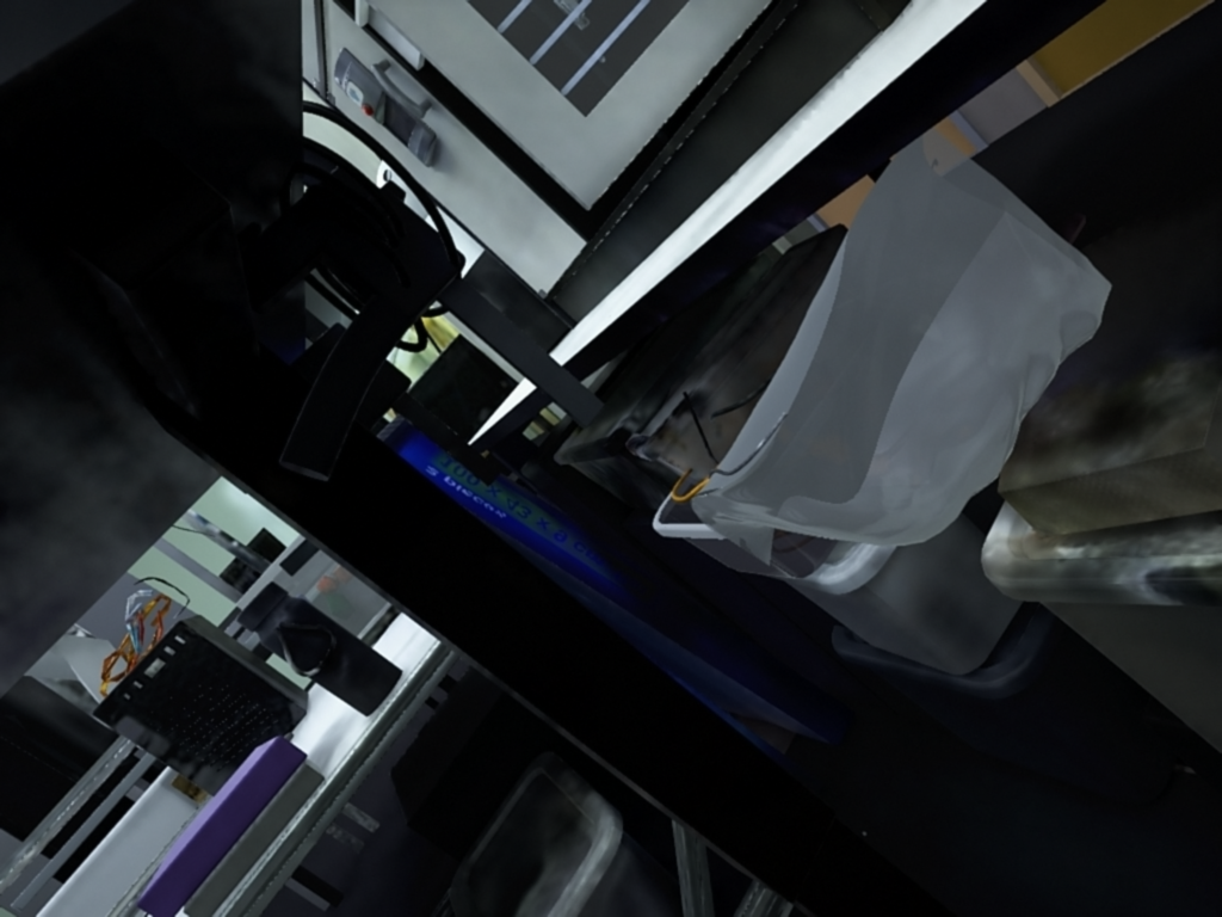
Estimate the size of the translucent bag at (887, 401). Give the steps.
Physical size ≈ 24.0 cm
Opposite edges: (799, 533), (1022, 202)
Size in pixels = √((1022 - 799)² + (533 - 202)²) = 399 px
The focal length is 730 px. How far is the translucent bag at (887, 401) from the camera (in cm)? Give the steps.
Distance from the camera = focal length × physical size / size in pixels = 730 × 24.0 / 399 = 43.9 cm
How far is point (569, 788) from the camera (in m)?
1.329
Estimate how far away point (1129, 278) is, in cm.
57.0
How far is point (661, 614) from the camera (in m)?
1.311
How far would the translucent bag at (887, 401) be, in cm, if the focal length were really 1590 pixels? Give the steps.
Distance from the camera = focal length × physical size / size in pixels = 1590 × 24.0 / 399 = 95.6 cm
